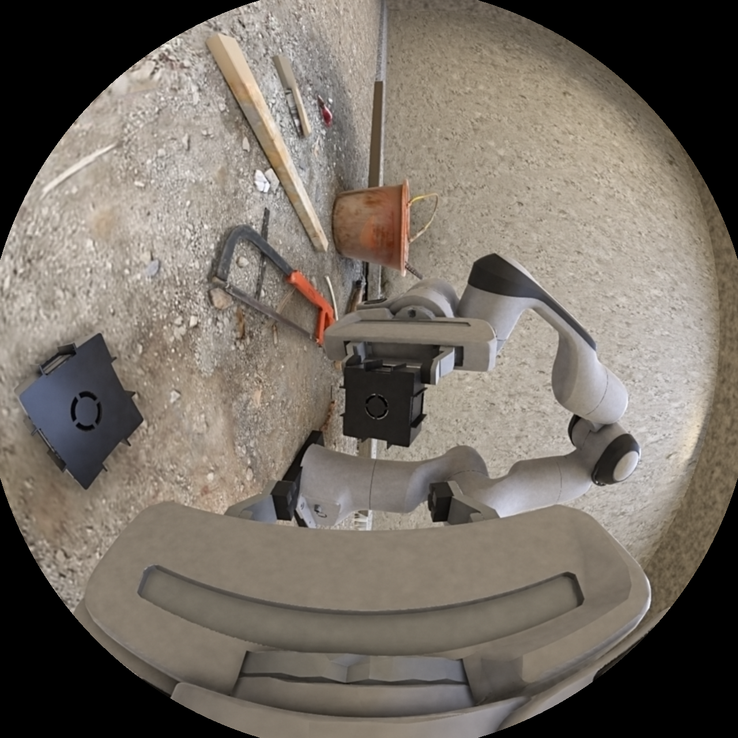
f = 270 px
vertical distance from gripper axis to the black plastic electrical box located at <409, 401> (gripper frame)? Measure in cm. Up: 3.2 cm.
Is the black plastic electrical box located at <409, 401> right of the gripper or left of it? Right.
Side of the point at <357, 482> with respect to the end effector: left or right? Left.
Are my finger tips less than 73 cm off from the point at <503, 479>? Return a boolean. True
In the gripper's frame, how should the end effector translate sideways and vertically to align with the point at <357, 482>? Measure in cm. Left: 1.7 cm / down: 19.4 cm.
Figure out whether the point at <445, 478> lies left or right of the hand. Right.
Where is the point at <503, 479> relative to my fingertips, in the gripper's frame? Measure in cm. Right: 25.4 cm / down: 17.8 cm / forward: 25.7 cm.
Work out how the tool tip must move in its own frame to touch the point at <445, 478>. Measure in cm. Right: 15.8 cm / down: 20.3 cm / forward: 31.7 cm.
